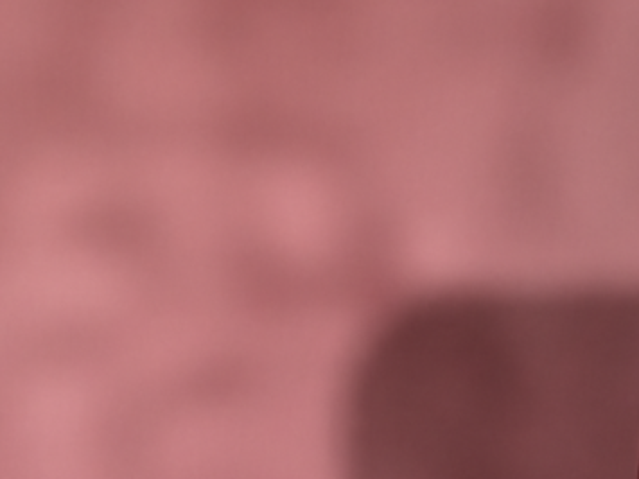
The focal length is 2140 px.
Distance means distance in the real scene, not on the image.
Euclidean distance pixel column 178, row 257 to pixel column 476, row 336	0.7 inches
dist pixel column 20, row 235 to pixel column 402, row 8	1.0 inches
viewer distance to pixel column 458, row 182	5.0 inches
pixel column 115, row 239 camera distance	5.0 inches
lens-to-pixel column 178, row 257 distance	5.0 inches
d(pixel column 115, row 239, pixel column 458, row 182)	0.8 inches
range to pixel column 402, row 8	4.9 inches
